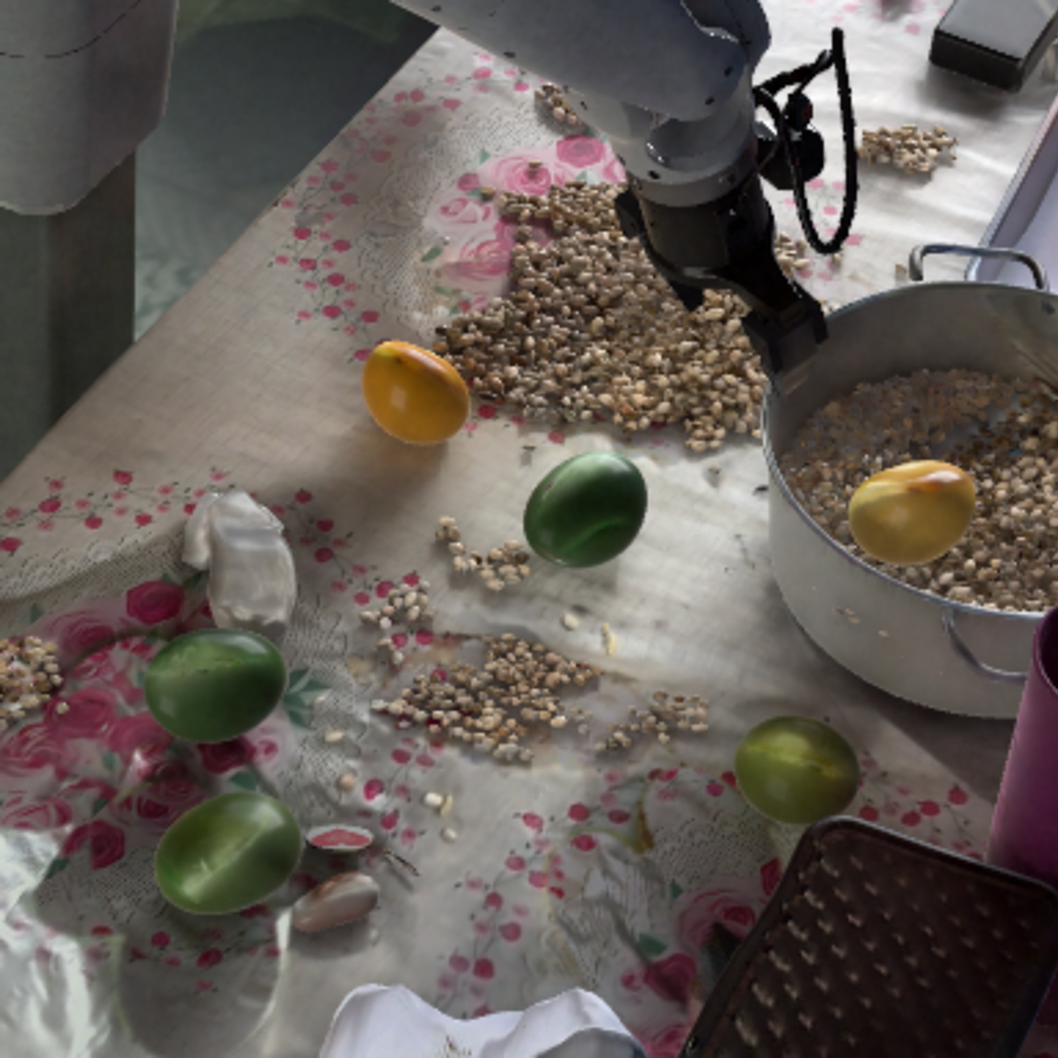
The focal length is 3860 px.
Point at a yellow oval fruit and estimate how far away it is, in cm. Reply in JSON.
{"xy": [921, 502], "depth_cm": 220.3}
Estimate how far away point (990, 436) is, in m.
2.373
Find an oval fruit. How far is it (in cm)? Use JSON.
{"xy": [389, 387], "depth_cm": 232.6}
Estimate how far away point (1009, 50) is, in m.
2.676
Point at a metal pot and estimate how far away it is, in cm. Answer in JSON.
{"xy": [968, 334], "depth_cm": 238.1}
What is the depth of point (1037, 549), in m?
2.282
